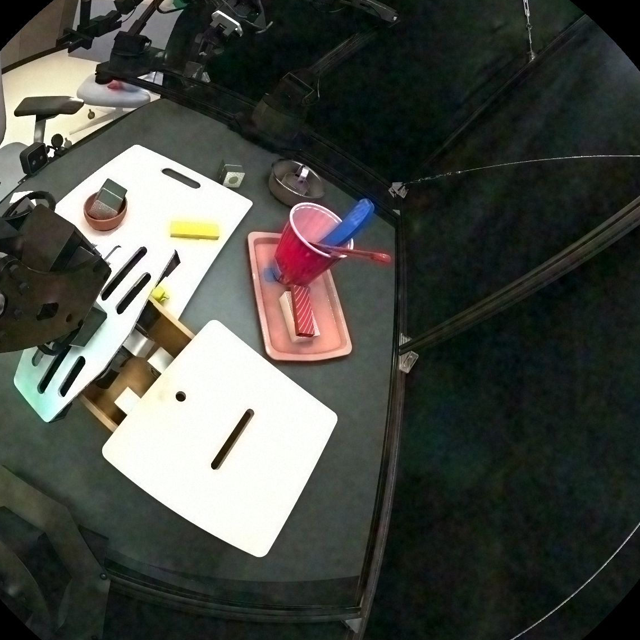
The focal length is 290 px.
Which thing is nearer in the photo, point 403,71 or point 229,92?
point 403,71

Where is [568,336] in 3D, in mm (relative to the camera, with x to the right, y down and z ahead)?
(288, 17, 243)

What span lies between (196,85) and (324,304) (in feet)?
2.62

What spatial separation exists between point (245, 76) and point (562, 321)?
947 mm

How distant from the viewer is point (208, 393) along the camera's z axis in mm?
209

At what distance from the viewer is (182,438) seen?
0.18 metres

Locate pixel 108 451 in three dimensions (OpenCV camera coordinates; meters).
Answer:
(-0.149, 0.092, 0.148)

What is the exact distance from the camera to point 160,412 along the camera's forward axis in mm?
182

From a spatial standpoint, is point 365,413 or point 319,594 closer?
point 319,594

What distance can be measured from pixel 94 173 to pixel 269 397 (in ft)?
1.51

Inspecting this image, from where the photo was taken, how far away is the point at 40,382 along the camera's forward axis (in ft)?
0.39

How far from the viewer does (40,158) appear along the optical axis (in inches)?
9.99

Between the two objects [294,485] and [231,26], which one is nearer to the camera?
[294,485]

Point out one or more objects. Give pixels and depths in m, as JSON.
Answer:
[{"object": "yellow flat block", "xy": [189, 231], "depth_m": 0.372}, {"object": "red striped block", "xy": [306, 325], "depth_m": 0.386}, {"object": "blue utensil", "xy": [362, 216], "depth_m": 0.375}]

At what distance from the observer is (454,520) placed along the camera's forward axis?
260mm

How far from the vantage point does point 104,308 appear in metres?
0.14

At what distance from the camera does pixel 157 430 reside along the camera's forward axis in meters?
0.17

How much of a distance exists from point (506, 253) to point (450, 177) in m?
0.36
